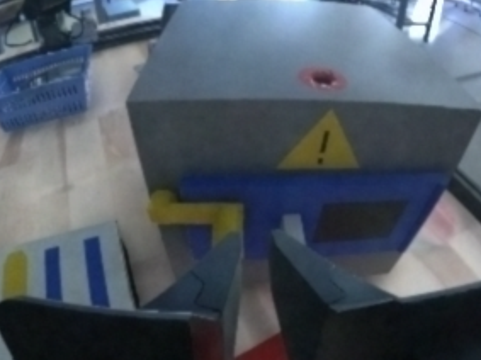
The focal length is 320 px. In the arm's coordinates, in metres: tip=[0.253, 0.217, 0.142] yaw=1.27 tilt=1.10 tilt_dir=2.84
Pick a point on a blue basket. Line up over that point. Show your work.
Blue basket: pixel (82, 87)
Going straight down, the gripper lands at: (246, 342)
Gap right in the picture ≈ -0.188 m
Gap up in the picture ≈ 0.266 m
Picture right, in the arm's axes = (cos(yaw), sin(yaw)) = (cos(1.27), sin(1.27)) = (0.296, 0.955)
Picture up, in the arm's axes = (-sin(yaw), cos(yaw)) = (-0.955, 0.296)
Move = gap right * picture right + gap up * picture up = -0.188 * (0.296, 0.955) + 0.266 * (-0.955, 0.296) = (-0.310, -0.101) m
Goal = tip + move = (0.253, 0.217) + (-0.310, -0.101) = (-0.057, 0.116) m
Distance to move = sqrt((-0.310)^2 + (-0.101)^2) = 0.326 m
Lined up to begin with (within 0.02 m)? 0.326 >= 0.02, so no
